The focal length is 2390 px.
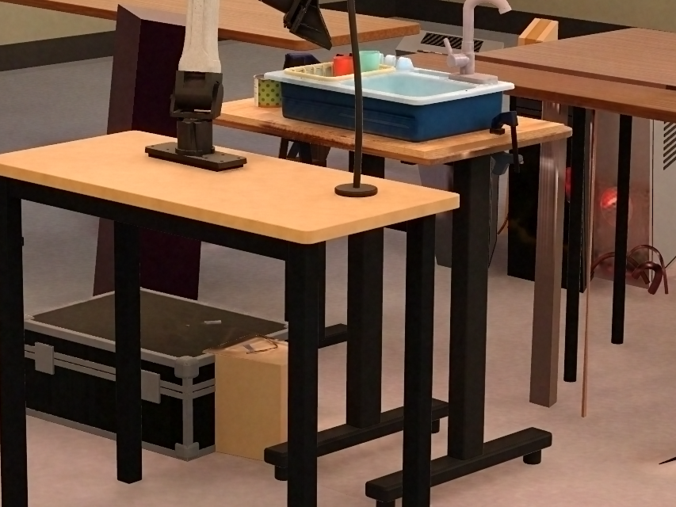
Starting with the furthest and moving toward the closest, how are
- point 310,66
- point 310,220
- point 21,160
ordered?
1. point 310,66
2. point 21,160
3. point 310,220

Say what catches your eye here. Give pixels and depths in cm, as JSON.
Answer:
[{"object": "blue toy sink", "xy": [442, 102], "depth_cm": 425.2}, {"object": "yellow dish rack", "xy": [287, 70], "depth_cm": 443.5}, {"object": "blue clamp", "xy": [509, 116], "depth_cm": 430.2}]

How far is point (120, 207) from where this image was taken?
4024mm

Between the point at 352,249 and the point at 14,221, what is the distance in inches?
28.63

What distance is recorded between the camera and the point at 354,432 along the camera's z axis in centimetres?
469.3

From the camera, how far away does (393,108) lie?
13.934 feet

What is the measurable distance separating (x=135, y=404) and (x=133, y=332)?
0.143 meters

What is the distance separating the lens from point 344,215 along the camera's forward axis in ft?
12.517

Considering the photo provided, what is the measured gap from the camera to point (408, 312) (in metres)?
3.997

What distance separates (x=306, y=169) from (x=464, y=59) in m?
0.415

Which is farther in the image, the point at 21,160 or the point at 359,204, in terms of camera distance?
the point at 21,160

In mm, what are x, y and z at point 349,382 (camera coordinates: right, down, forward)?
(22, 254, 4711)

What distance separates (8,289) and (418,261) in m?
0.778

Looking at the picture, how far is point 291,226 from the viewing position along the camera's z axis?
373.6 cm

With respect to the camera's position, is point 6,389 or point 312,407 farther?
point 6,389

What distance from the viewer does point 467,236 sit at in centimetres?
442.4

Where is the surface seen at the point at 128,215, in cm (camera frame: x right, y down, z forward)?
(-35.1, -6.5, 401.3)

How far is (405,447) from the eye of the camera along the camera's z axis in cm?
405.5
